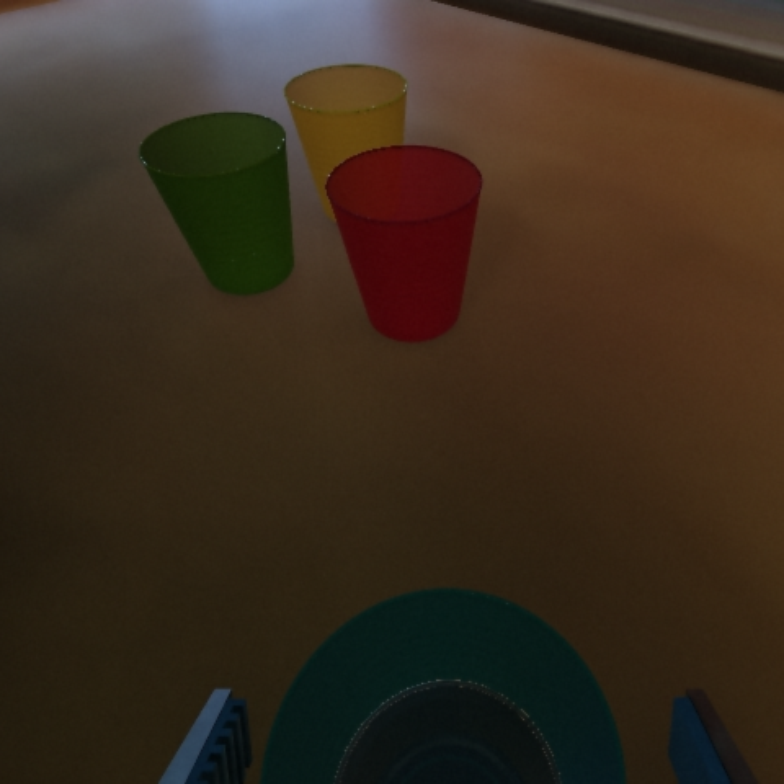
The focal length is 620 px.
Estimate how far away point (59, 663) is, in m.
0.222
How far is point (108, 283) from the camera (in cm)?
37.7
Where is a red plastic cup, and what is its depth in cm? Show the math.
Location: (430, 214)
Edges: (378, 331), (410, 145)
Apparent size = sqrt((410 - 378)**2 + (331 - 145)**2) = 189 px
Physical size ~ 9.8 cm
Distance from the camera = focal length * physical size / apparent size = 620 * 9.8 / 189 = 32.1 cm
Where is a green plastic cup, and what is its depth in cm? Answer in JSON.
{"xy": [231, 200], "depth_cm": 31.2}
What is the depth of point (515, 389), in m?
0.315
